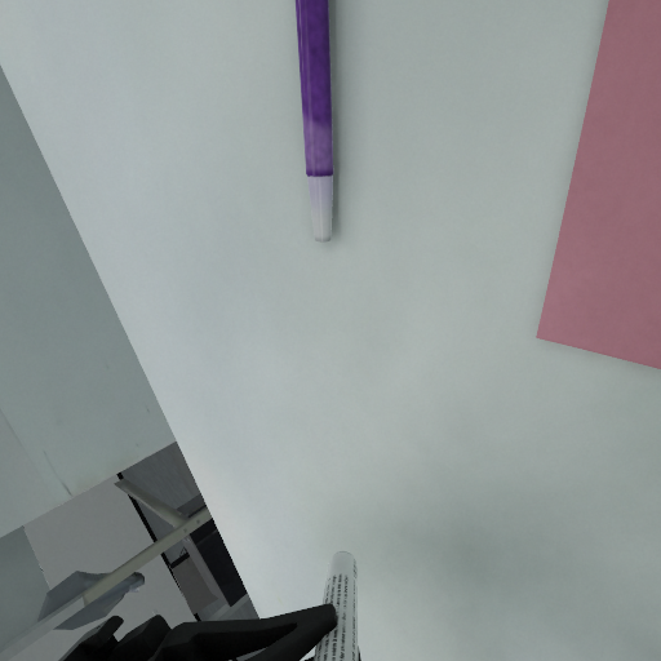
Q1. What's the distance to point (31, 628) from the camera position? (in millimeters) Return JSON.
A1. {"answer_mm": 1090}

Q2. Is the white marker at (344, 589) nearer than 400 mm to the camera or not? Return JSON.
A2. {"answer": true}

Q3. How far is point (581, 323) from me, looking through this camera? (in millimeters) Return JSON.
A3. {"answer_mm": 174}

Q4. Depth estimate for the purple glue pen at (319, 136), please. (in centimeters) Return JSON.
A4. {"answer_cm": 23.4}

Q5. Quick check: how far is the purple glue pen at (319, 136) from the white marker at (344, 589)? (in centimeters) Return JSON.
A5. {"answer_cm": 22.4}

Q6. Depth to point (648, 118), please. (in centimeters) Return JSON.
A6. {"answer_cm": 14.3}

